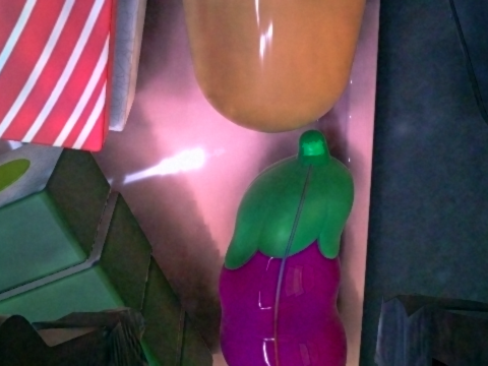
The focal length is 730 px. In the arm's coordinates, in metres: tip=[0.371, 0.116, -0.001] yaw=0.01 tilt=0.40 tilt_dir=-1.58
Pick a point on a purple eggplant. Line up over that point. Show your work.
Purple eggplant: pixel (271, 322)
Spot straight below the gripper: (258, 244)
Gap right in the image ≈ 0.004 m
Gap up in the image ≈ -0.021 m
Image right, in the arm's axes = (cos(yaw), sin(yaw)) = (cos(0.01), sin(0.01)) = (1.000, 0.010)
Image up, in the arm's axes = (-sin(yaw), cos(yaw)) = (-0.010, 1.000)
Move = gap right × image right + gap up × image up = 0.004 × (1.000, 0.010) + (-0.021) × (-0.010, 1.000) = (0.004, -0.021) m
New position = tip + move = (0.371, 0.116) + (0.004, -0.021) = (0.375, 0.095) m
Distance to move = √(0.004² + (-0.021)²) = 0.021 m
Lined up before the move (within 0.02 m)? 0.021 ≥ 0.02, so no
